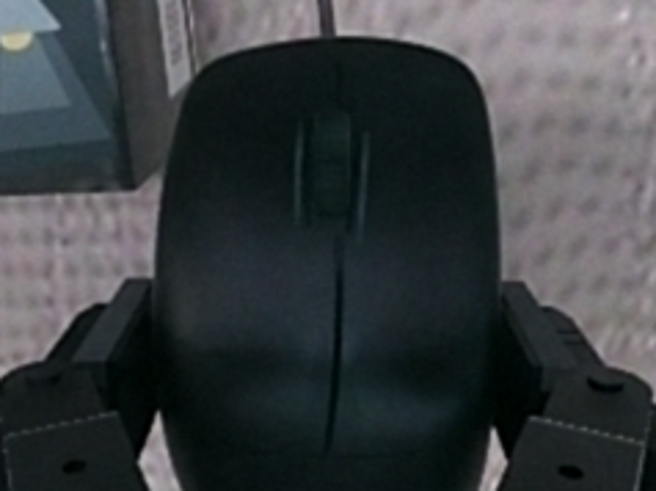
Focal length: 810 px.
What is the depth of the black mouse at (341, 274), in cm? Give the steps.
True span ≈ 5.6 cm
Edges: (154, 271), (501, 277)
Apparent span = √((501 - 154)² + (277 - 271)²) = 347 px
Depth = focal length · true span / apparent span = 810 · 5.6 / 347 = 13.1 cm
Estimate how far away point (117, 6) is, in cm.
19.6
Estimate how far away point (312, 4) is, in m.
0.256
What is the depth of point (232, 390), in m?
0.128
